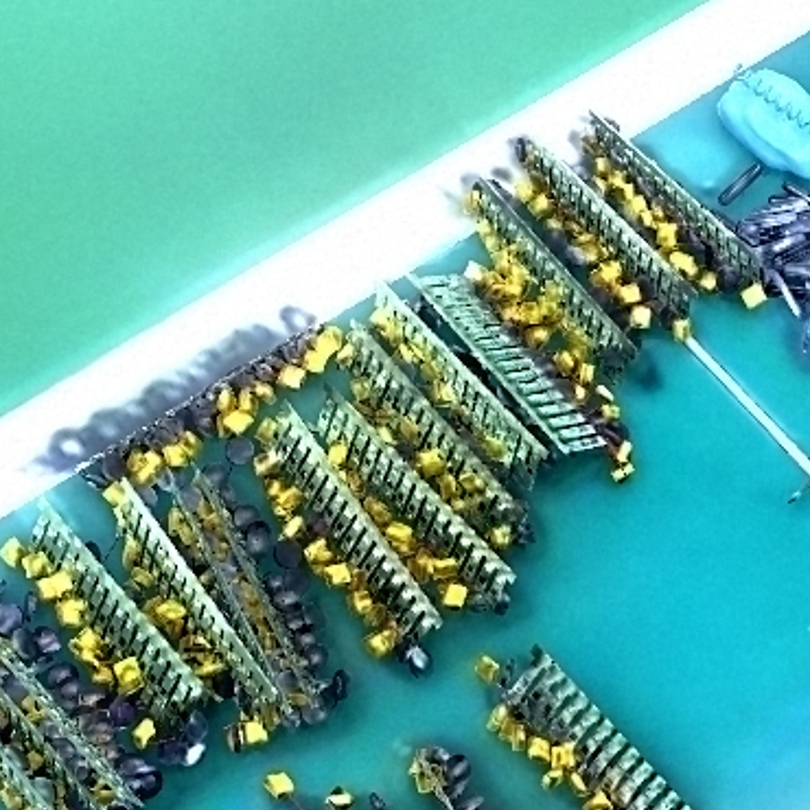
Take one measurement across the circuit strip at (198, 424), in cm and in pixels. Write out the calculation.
Physical span ≈ 12.8 cm
Opposite edges: (94, 489), (341, 337)
Span in the image = √((341 - 94)² + (489 - 337)²) = 290 px
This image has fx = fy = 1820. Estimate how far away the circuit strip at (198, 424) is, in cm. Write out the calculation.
Depth = focal length × physical span / span in the image = 1820 × 12.8 / 290 = 80.3 cm
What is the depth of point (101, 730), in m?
0.728
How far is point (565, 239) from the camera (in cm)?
86.2
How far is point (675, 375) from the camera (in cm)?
83.2
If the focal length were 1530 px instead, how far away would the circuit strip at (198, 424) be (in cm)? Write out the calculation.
Depth = focal length × physical span / span in the image = 1530 × 12.8 / 290 = 67.5 cm
